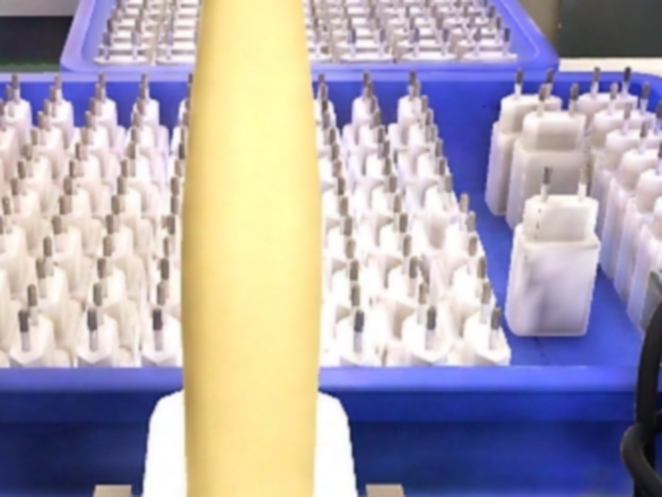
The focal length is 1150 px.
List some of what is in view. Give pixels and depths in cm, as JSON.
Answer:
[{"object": "test plug", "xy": [241, 380], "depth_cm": 10.8}]

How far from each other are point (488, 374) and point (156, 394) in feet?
0.418

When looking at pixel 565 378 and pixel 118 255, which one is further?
pixel 118 255

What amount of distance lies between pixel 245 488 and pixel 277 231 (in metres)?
0.029

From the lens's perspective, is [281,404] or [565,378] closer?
[281,404]

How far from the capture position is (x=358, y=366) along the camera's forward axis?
0.453 m

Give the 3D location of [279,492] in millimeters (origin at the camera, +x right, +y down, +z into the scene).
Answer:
(-5, 24, 117)

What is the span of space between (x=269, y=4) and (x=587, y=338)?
53.8 centimetres

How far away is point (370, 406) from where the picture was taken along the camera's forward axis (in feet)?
1.451

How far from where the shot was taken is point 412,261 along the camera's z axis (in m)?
0.492

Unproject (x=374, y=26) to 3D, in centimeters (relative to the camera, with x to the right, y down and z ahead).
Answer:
(2.9, -14.8, 76.7)

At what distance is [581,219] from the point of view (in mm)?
582

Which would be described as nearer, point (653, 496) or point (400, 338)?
point (653, 496)

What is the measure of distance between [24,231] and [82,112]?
0.564 ft

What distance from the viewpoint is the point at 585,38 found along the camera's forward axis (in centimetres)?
103.1

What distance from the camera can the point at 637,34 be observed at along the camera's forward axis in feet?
3.424

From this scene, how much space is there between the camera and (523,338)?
0.609 m

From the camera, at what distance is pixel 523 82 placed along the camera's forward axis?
72.0 cm
